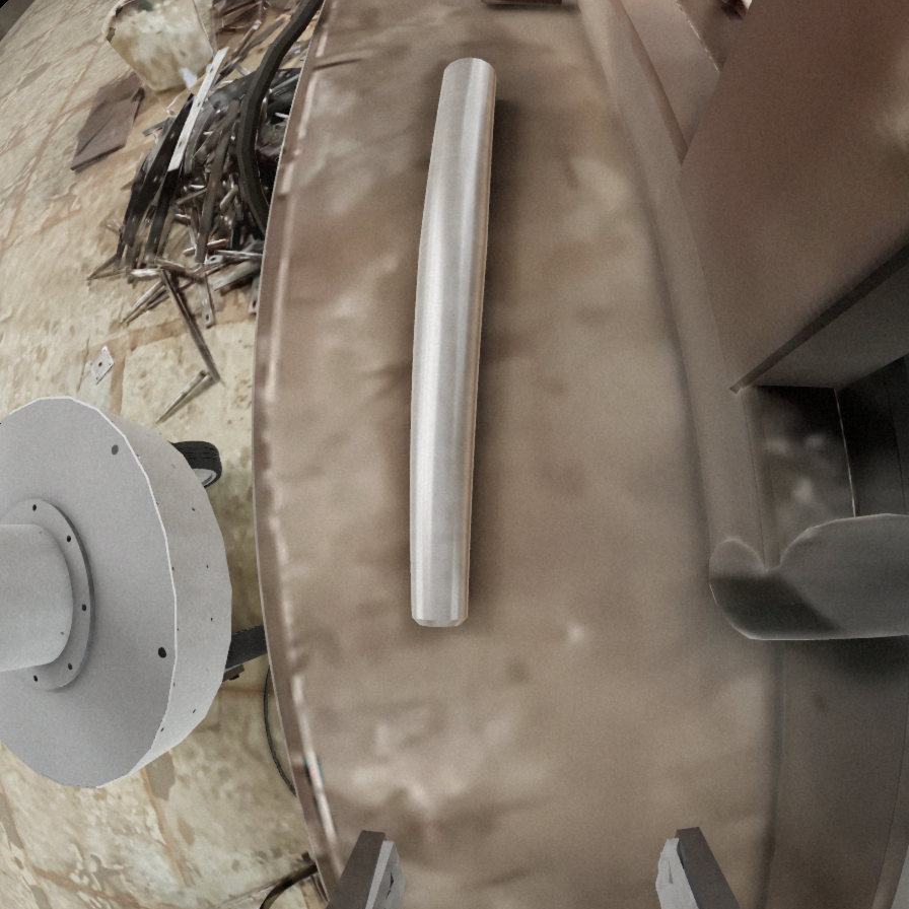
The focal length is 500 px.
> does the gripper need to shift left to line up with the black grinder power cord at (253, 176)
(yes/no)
yes
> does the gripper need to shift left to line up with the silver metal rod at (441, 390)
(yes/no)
yes
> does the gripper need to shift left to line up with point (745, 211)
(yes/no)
no
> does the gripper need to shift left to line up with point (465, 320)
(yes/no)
yes
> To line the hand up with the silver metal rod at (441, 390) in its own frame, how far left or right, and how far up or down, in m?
Move 0.02 metres to the left and 0.08 metres up.
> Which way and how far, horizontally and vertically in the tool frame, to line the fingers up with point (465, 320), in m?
To center point (465, 320) on the tool axis, the gripper moves 0.01 metres to the left and 0.10 metres up.
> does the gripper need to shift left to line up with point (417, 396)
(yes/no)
yes
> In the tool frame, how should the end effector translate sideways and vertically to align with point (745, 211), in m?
The sideways and vertical offset from the gripper's axis to point (745, 211) is 0.03 metres to the right and 0.11 metres up.
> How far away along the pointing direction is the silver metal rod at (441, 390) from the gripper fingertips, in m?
About 0.03 metres along the axis.
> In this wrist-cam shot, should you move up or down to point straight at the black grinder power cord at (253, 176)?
Up, as the camera sees it.
